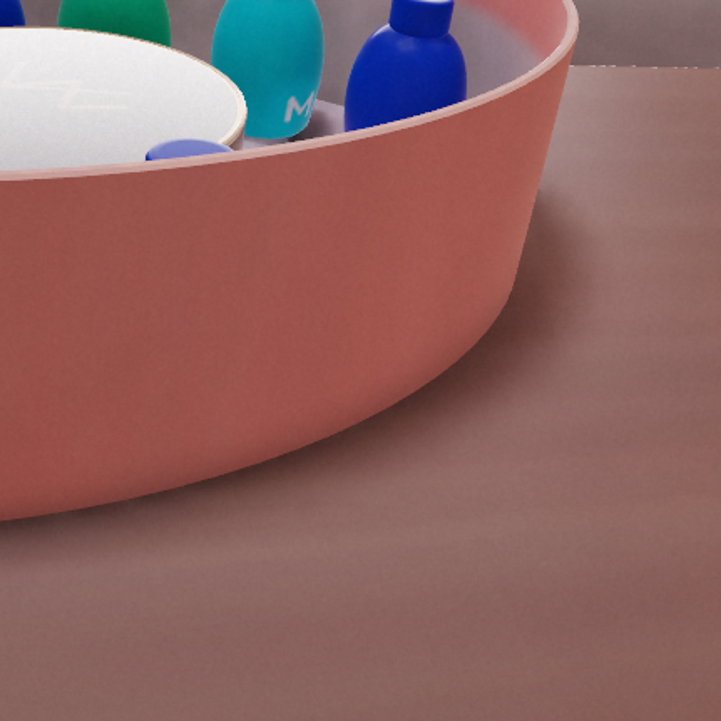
> Tell me how far into the scene the spot at column 199, row 30 sits, measured from the camera. Measure in mm.
266 mm.
> distance from camera to the spot at column 204, row 204 in mm?
125 mm.
> I need to know: is the spot at column 32, row 119 nearer the camera than the spot at column 7, row 39 is? Write 1 for yes and 0 for no.
1
> Need the closer of the spot at column 253, row 383 and the spot at column 184, row 174 to the camera.
The spot at column 184, row 174.
> Measure the straight-line distance from the spot at column 184, row 174 to the spot at column 32, row 119. Measure in mm.
69 mm.
> Compute the depth of the spot at column 306, row 444 in camera coordinates. Measure in mm.
162 mm.
> I'm wondering how far the spot at column 253, row 383 is from the spot at column 306, row 444. Measure in mm.
19 mm.
